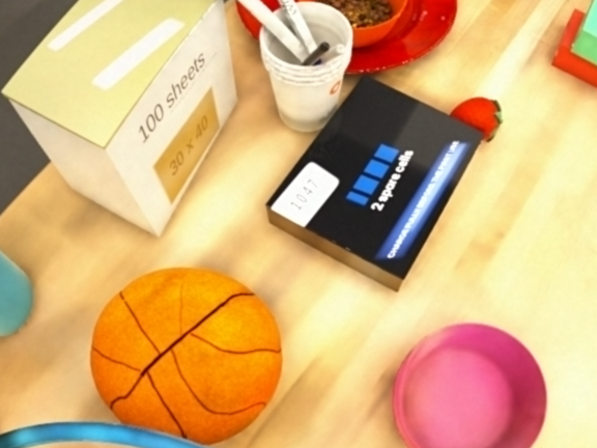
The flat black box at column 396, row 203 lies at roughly 0.45 metres from the camera.
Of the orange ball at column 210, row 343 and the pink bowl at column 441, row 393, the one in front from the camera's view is the orange ball.
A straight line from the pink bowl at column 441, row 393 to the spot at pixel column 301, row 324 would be 0.13 metres long.
